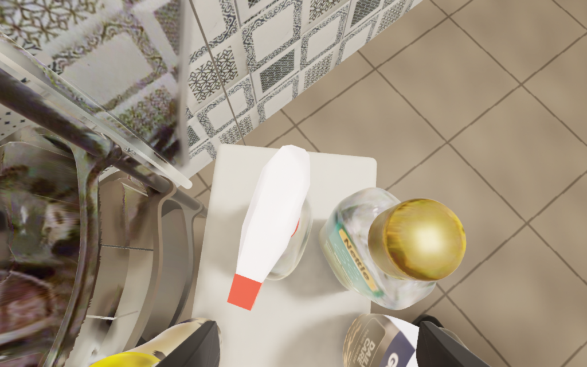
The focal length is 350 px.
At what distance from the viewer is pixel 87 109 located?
46.5 cm

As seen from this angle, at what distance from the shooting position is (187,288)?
756 mm

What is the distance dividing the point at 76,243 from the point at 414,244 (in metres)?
0.379

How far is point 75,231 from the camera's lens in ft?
1.274

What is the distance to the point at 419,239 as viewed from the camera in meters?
0.159

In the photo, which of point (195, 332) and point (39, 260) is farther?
point (39, 260)

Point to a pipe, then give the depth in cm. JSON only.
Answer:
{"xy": [14, 57], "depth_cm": 34.4}

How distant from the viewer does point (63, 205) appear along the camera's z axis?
1.249ft

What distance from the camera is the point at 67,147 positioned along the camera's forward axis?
1.366 feet

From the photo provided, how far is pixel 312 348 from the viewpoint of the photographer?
1.198ft

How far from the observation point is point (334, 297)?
37.7 cm

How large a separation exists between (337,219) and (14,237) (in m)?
0.330

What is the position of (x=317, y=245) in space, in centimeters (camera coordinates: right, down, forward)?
(2.7, 7.0, 39.0)

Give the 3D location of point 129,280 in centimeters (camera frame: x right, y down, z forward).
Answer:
(-24.5, 14.5, 51.7)

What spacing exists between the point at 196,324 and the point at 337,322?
14.6cm

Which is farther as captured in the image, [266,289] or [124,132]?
[124,132]

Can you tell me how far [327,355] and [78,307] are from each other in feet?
0.867

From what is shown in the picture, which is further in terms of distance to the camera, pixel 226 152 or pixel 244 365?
pixel 226 152
